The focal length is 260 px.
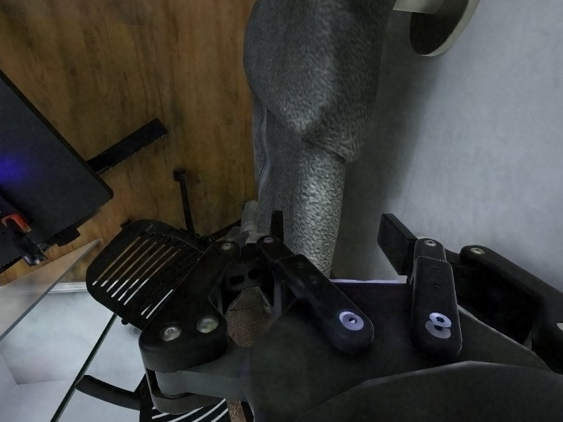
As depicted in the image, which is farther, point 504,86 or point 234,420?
point 234,420

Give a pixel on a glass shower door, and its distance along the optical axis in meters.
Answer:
(9, 312), 0.934 meters

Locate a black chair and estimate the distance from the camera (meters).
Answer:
(188, 255), 0.926 meters

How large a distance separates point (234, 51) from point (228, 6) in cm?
15.6

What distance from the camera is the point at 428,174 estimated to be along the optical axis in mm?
180

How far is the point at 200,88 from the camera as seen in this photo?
1.141m

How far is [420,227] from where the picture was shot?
0.190 metres

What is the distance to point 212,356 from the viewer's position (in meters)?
0.072

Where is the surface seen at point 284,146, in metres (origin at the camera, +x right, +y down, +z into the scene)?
(0.003, -0.070, 0.284)

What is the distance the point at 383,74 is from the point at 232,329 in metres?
0.325

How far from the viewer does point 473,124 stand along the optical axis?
145mm

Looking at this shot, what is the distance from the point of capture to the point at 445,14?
155 millimetres

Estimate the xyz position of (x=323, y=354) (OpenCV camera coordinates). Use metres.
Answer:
(0.011, 0.038, 0.068)

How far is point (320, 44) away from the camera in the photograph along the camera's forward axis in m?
0.137

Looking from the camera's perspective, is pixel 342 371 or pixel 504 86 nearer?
pixel 342 371

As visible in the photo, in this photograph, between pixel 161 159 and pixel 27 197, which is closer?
pixel 27 197

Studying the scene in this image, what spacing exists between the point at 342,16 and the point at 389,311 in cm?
13.5

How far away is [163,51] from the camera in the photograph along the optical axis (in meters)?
1.070

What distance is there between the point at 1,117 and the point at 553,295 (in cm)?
72.0
